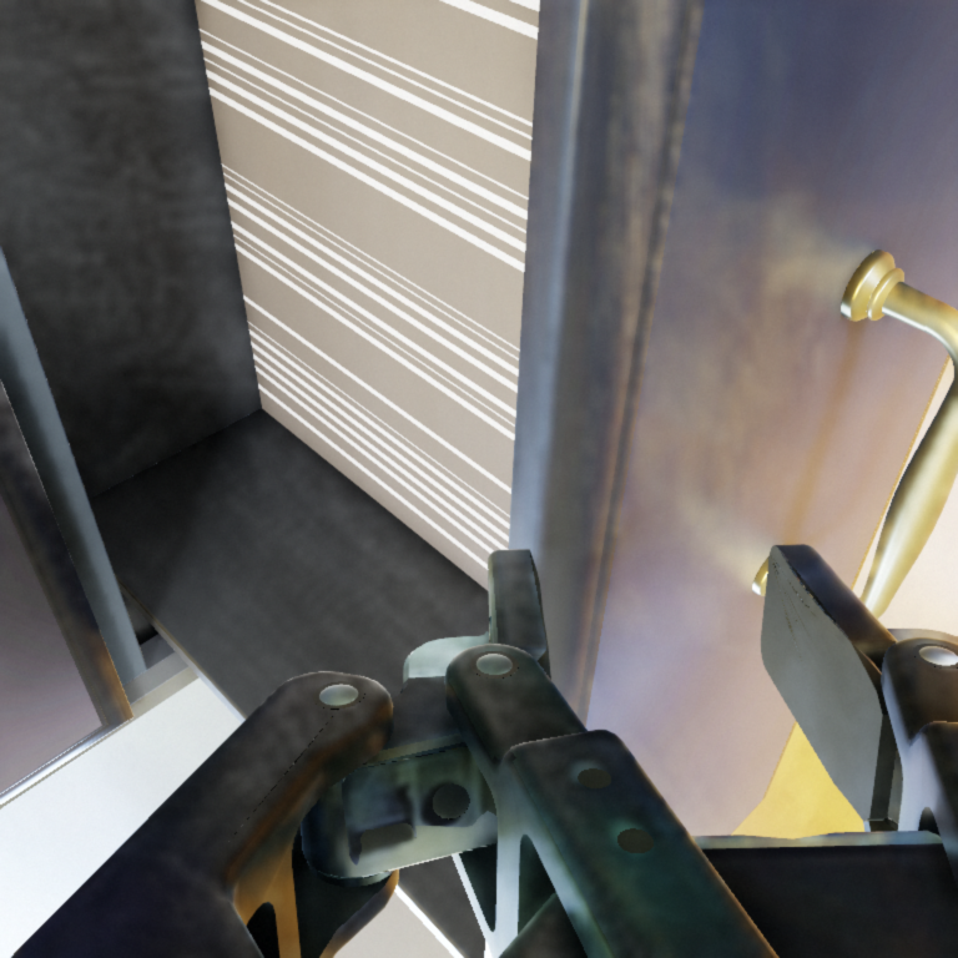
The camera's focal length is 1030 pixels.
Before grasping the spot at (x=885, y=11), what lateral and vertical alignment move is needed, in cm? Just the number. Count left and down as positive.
-4.0, -9.1
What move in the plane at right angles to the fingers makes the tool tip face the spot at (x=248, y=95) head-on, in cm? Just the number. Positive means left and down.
+12.9, -8.6
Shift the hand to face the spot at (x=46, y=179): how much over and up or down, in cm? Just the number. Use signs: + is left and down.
+22.4, -4.8
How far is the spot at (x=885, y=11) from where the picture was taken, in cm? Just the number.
17.0
